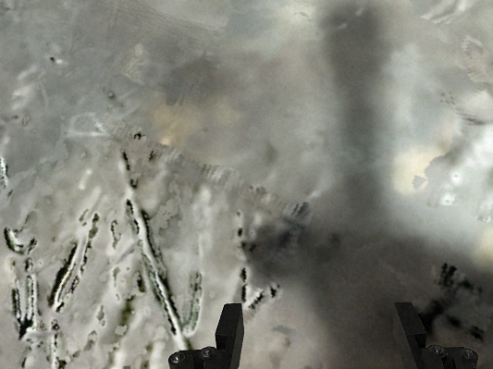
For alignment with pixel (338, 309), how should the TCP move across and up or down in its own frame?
1.5 cm right; 3.6 cm down
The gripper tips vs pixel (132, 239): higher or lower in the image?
lower
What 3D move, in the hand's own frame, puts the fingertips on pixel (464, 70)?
10.0 cm right; 8.8 cm up; 13.7 cm forward
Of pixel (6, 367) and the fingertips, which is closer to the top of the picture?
the fingertips
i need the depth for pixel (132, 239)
27.5 cm
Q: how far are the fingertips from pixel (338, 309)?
6.9 cm
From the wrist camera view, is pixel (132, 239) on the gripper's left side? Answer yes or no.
yes
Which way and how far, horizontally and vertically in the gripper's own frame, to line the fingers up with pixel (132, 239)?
11.4 cm left; 1.4 cm down
